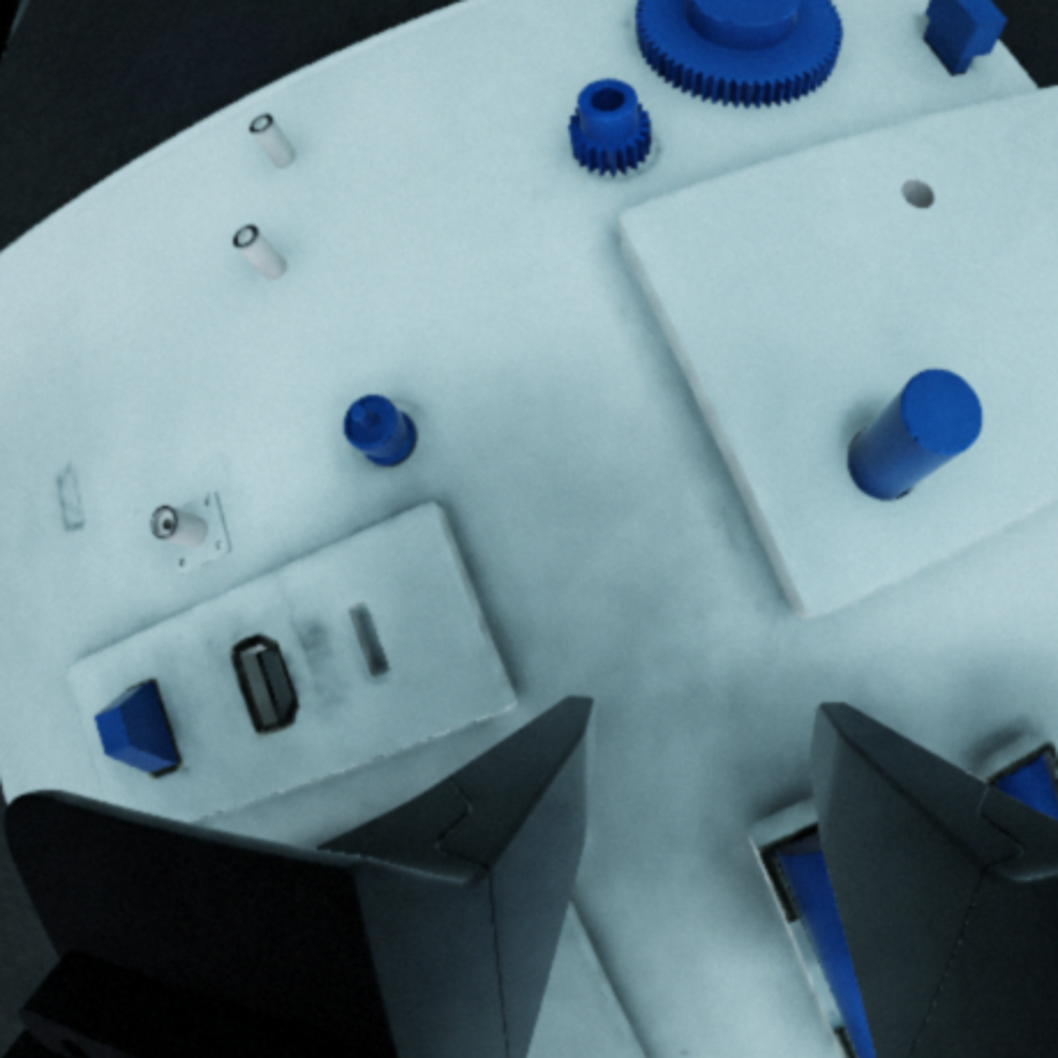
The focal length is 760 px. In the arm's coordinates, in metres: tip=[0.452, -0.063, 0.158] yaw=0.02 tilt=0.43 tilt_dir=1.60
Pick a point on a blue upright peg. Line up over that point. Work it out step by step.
Blue upright peg: at (952, 419)
Where the gripper would land: (686, 707)
Offset right in the picture ≈ 0.044 m
Offset up in the picture ≈ 0.053 m
Picture right, in the arm's axes = (cos(yaw), sin(yaw)) = (cos(0.02), sin(0.02)) = (1.000, 0.020)
Picture up, in the arm's axes = (-sin(yaw), cos(yaw)) = (-0.020, 1.000)
Move = offset right × picture right + offset up × picture up = 0.044 × (1.000, 0.020) + 0.053 × (-0.020, 1.000) = (0.043, 0.054) m
New position = tip + move = (0.452, -0.063) + (0.043, 0.054) = (0.495, -0.009) m
Distance to move = √(0.043² + 0.054²) = 0.069 m
Lined up before moving (within 0.02 m)? 0.069 ≥ 0.02, so no
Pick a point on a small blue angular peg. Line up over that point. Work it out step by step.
Small blue angular peg: at (139, 740)
Where the gripper would land: (686, 707)
Offset right in the picture ≈ -0.124 m
Offset up in the picture ≈ -0.018 m
Picture right, in the arm's axes = (cos(yaw), sin(yaw)) = (cos(0.02), sin(0.02)) = (1.000, 0.020)
Picture up, in the arm's axes = (-sin(yaw), cos(yaw)) = (-0.020, 1.000)
Move = offset right × picture right + offset up × picture up = -0.124 × (1.000, 0.020) + (-0.018) × (-0.020, 1.000) = (-0.124, -0.020) m
New position = tip + move = (0.452, -0.063) + (-0.124, -0.020) = (0.328, -0.083) m
Distance to move = √((-0.124)² + (-0.020)²) = 0.126 m
Lined up before moving (within 0.02 m)? 0.126 ≥ 0.02, so no
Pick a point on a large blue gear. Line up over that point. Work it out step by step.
Large blue gear: at (724, 42)
Where the gripper would land: (686, 707)
Offset right in the picture ≈ 0.010 m
Offset up in the picture ≈ 0.177 m
Picture right, in the arm's axes = (cos(yaw), sin(yaw)) = (cos(0.02), sin(0.02)) = (1.000, 0.020)
Picture up, in the arm's axes = (-sin(yaw), cos(yaw)) = (-0.020, 1.000)
Move = offset right × picture right + offset up × picture up = 0.010 × (1.000, 0.020) + 0.177 × (-0.020, 1.000) = (0.006, 0.177) m
New position = tip + move = (0.452, -0.063) + (0.006, 0.177) = (0.458, 0.114) m
Distance to move = √(0.006² + 0.177²) = 0.177 m
Lined up before moving (within 0.02 m)? 0.177 ≥ 0.02, so no
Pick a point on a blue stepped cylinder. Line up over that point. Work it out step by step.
Blue stepped cylinder: at (380, 444)
Where the gripper would land: (686, 707)
Offset right in the picture ≈ -0.070 m
Offset up in the picture ≈ 0.054 m
Picture right, in the arm's axes = (cos(yaw), sin(yaw)) = (cos(0.02), sin(0.02)) = (1.000, 0.020)
Picture up, in the arm's axes = (-sin(yaw), cos(yaw)) = (-0.020, 1.000)
Move = offset right × picture right + offset up × picture up = -0.070 × (1.000, 0.020) + 0.054 × (-0.020, 1.000) = (-0.071, 0.053) m
New position = tip + move = (0.452, -0.063) + (-0.071, 0.053) = (0.381, -0.010) m
Distance to move = √((-0.071)² + 0.053²) = 0.089 m
Lined up before moving (within 0.02 m)? 0.089 ≥ 0.02, so no
